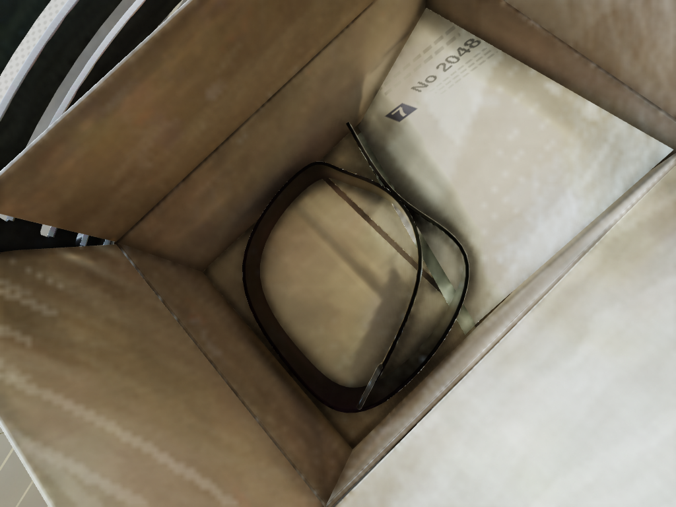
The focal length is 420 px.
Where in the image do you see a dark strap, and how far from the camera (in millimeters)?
(253, 295), 369 millimeters

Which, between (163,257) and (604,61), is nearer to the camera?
(604,61)

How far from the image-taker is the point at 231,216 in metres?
0.370

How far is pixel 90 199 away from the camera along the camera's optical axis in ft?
0.771

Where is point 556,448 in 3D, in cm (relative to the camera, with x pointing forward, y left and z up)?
(21.1, -11.1, -9.9)

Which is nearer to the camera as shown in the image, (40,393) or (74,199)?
(40,393)

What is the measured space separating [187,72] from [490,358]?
0.735 feet

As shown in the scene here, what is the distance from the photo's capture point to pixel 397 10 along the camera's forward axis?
1.056 ft

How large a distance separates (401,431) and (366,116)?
283 millimetres

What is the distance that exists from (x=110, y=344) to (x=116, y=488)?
7.6 cm

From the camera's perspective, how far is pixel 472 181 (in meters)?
0.339

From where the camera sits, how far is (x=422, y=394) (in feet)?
0.944

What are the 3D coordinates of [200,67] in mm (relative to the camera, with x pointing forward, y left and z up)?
(220, 73, 98)

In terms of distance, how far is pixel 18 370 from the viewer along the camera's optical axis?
18.4 cm

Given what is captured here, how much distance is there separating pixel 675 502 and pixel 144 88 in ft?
1.038

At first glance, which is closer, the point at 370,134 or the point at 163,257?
the point at 163,257

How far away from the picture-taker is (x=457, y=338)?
1.172 feet

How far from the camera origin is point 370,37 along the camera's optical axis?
322mm
